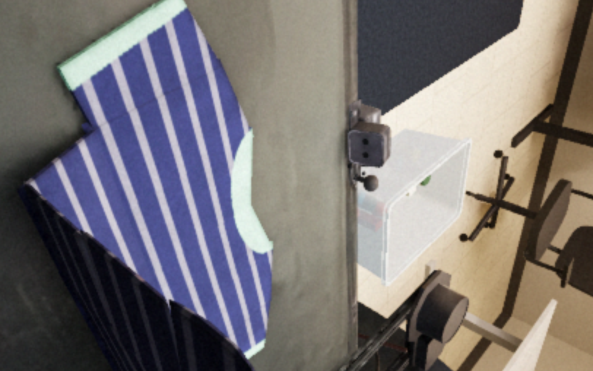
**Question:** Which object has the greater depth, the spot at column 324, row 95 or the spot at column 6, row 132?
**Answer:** the spot at column 324, row 95

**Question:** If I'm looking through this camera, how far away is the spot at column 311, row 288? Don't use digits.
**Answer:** seventy centimetres

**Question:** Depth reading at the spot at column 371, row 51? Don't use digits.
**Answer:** one hundred ninety-three centimetres

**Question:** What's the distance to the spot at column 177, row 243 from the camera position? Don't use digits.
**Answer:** forty-seven centimetres

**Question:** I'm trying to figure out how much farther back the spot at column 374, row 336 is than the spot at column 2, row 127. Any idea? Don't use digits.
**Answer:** fifty-seven centimetres

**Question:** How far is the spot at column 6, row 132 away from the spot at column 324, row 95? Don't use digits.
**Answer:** thirty-three centimetres

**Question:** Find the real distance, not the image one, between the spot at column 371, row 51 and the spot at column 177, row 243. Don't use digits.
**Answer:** one hundred sixty-one centimetres

